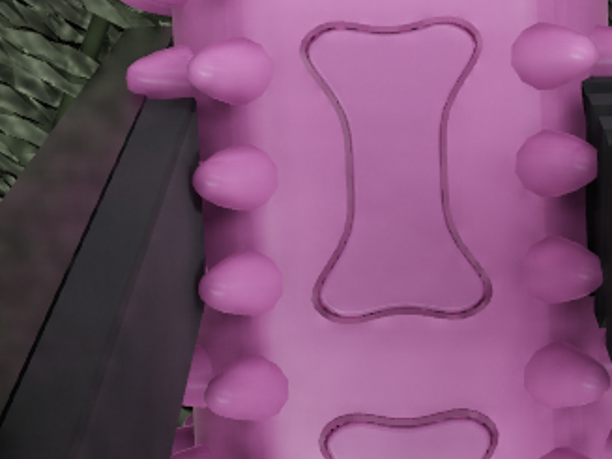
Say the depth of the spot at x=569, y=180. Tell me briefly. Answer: Estimated at 76mm.
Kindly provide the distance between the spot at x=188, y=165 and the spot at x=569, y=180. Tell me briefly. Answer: Close to 21mm.
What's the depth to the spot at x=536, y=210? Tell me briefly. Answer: I'd estimate 78mm.
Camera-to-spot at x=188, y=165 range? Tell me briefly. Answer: 78mm.
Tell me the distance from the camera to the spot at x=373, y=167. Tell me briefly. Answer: Looks like 78mm.
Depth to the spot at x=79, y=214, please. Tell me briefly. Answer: Around 66mm.
